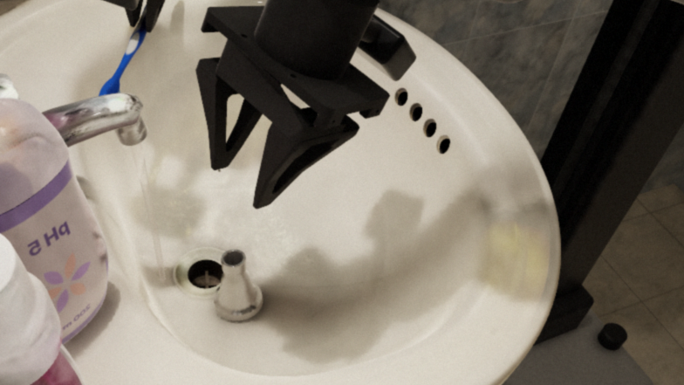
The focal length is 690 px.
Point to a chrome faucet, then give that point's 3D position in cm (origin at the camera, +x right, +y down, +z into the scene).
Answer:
[102,118], at (-15.8, -4.9, 44.8)

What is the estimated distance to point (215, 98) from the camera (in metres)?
0.411

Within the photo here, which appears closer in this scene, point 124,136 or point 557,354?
point 124,136

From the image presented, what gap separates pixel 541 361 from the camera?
3.823 ft

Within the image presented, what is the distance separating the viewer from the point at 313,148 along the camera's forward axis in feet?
1.427

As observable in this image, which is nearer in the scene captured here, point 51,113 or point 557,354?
point 51,113

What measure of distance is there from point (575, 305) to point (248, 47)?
91.7 cm

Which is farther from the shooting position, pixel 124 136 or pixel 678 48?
pixel 678 48

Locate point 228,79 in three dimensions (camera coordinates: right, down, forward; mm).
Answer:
(-66, -64, 397)

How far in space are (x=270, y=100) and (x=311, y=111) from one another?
29 millimetres

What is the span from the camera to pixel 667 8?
788 mm

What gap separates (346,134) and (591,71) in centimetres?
56.4

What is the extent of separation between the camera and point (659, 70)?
816 mm

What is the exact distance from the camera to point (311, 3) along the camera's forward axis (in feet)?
1.190

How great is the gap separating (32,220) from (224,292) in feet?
0.869

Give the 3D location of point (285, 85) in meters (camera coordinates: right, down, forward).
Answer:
(-0.031, -0.057, 0.376)

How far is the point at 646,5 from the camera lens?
0.793 m

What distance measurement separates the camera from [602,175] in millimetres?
930
